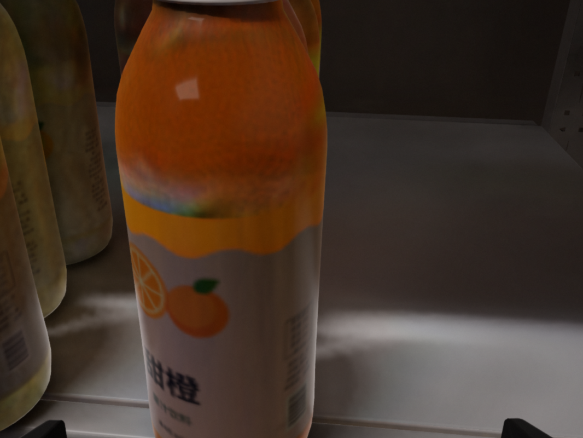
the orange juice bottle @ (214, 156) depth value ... 6.0 inches.
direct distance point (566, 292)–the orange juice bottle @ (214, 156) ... 11.3 inches.
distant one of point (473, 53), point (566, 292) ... Point (473, 53).
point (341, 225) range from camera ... 16.9 inches.
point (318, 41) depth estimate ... 12.2 inches.
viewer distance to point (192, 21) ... 5.9 inches.
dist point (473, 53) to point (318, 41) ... 16.5 inches.
